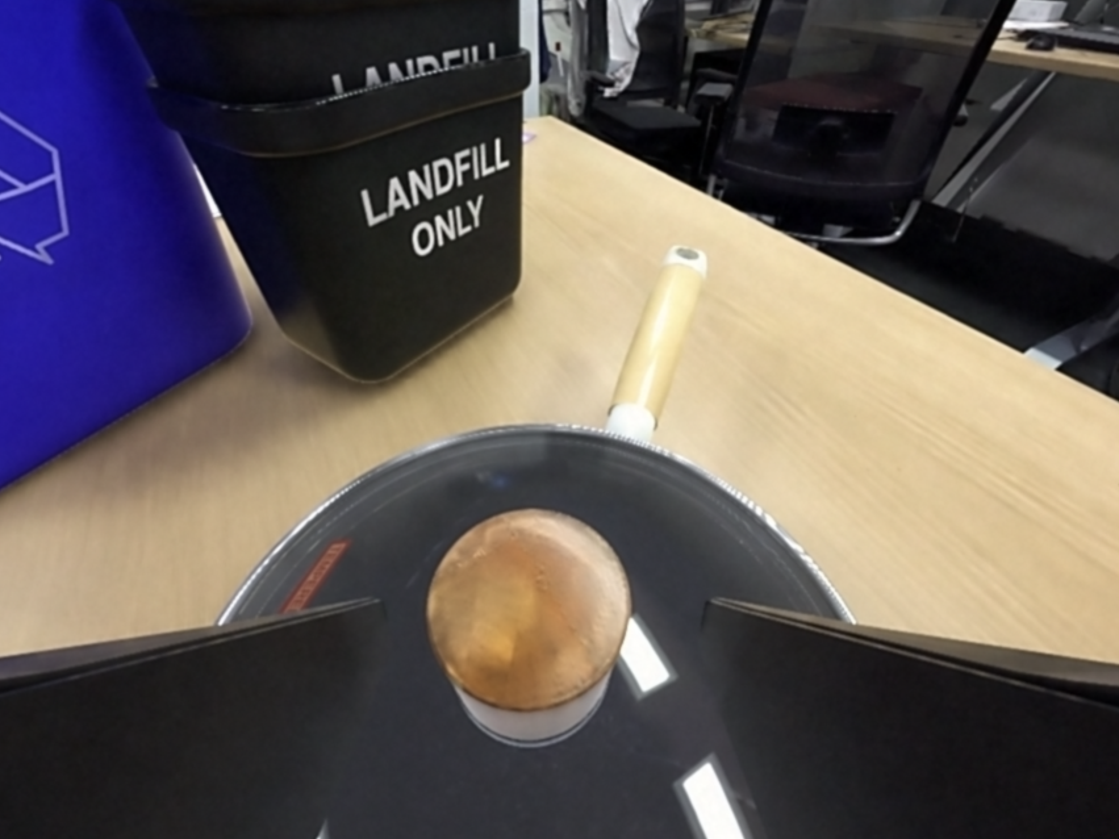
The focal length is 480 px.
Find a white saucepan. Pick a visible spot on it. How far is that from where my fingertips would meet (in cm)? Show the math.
Where the fingertips would meet: at (544, 621), depth ≈ 9.3 cm
White saucepan: at (651, 374), depth ≈ 20.6 cm
Ahead = object depth - fingertip depth = 20.6 - 9.3 = 11.3 cm
Right of the fingertips ≈ 4.4 cm
Down from the fingertips ≈ -5.4 cm
Total distance = √(ahead² + right² + down²) = √(11.3² + 4.4² + (-5.4)²) = 13.3 cm
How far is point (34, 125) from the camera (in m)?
0.22
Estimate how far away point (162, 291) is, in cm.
28.8
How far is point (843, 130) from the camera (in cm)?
120.2
